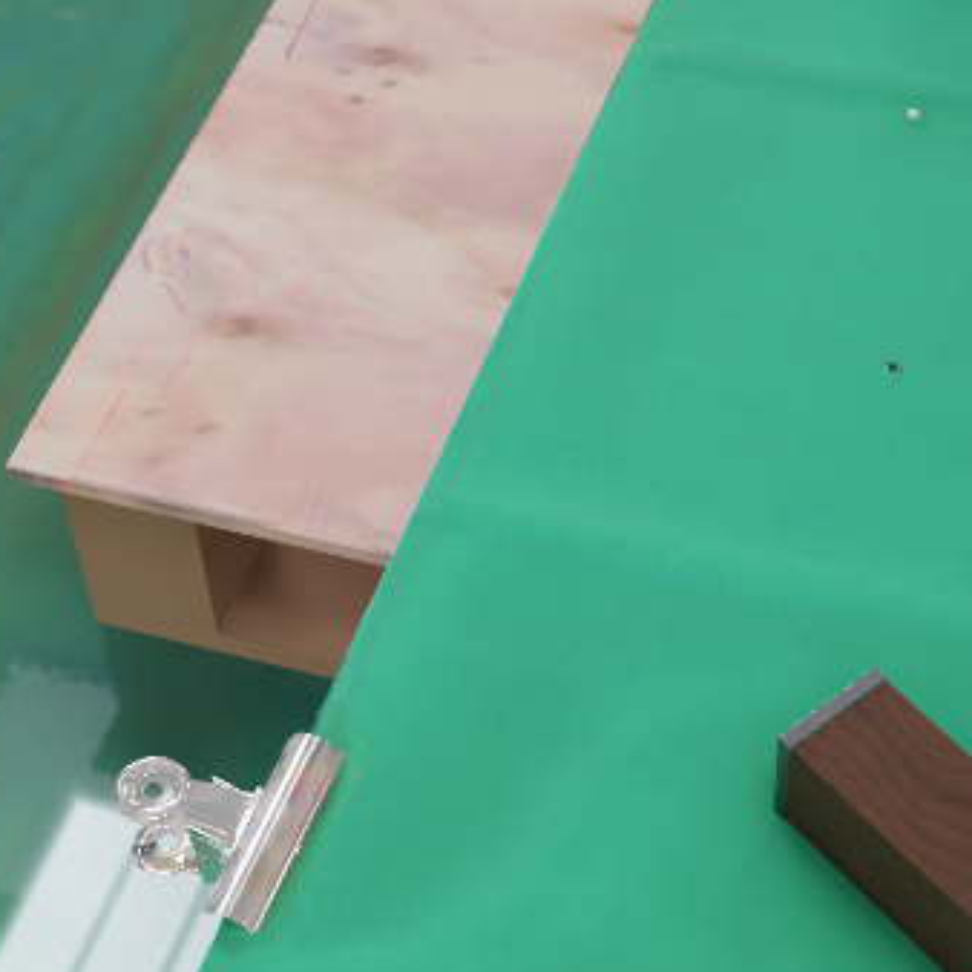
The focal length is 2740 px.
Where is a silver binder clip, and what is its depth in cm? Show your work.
Position in the image: (251, 832)
Edges: (135, 761), (301, 844)
Size in pixels = √((301 − 135)² + (844 − 761)²) = 186 px
Actual size ≈ 6.4 cm
Depth = focal length × actual size ÷ size in pixels = 2740 × 6.4 ÷ 186 = 94.3 cm
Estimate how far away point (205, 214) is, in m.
1.82
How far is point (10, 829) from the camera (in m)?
1.71
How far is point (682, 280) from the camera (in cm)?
106.7
